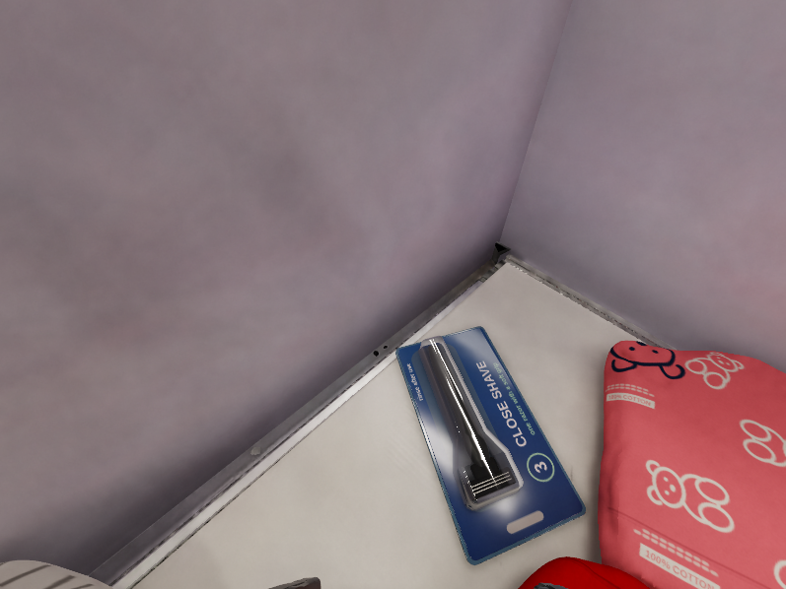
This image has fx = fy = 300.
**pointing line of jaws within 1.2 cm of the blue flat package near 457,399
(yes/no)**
No

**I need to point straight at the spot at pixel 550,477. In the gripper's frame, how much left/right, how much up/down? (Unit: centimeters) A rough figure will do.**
Right: 11 cm, down: 6 cm

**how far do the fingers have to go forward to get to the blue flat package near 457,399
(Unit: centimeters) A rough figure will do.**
About 17 cm

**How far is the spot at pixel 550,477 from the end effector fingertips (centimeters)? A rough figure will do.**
About 19 cm

